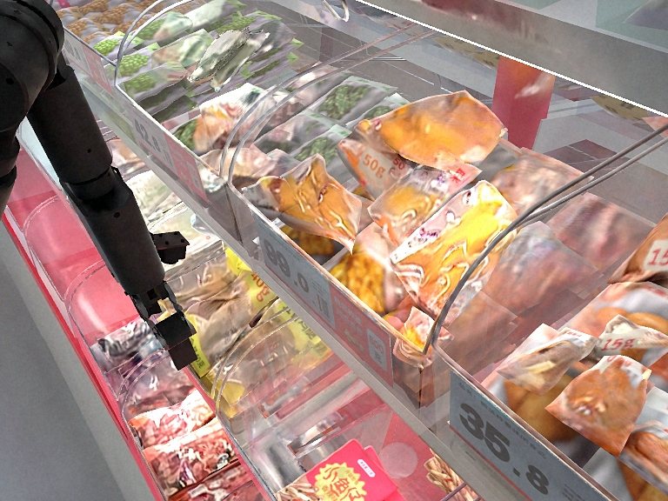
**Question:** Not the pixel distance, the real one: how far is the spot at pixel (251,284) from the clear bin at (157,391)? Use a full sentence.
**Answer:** In the real scene, the spot at pixel (251,284) and the clear bin at (157,391) are separated by 216 mm, point to point.

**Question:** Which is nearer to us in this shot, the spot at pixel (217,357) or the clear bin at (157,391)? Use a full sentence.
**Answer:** Of the spot at pixel (217,357) and the clear bin at (157,391), the one in front from the camera's view is the spot at pixel (217,357).

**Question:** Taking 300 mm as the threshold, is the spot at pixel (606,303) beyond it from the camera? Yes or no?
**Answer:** Yes.

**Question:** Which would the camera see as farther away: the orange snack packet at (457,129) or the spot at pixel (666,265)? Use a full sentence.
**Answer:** Of the orange snack packet at (457,129) and the spot at pixel (666,265), the one with the larger depth is the orange snack packet at (457,129).

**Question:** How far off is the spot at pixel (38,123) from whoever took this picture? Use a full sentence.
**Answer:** The spot at pixel (38,123) appears at a camera distance of 498 mm.

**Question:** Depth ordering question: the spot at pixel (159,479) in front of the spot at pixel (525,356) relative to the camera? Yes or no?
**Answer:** No.

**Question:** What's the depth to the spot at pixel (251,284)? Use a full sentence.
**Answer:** Seen from the camera, the spot at pixel (251,284) lies at a depth of 875 mm.

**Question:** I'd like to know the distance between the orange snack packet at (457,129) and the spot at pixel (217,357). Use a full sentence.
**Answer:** In the real scene, the orange snack packet at (457,129) and the spot at pixel (217,357) are separated by 379 mm, point to point.

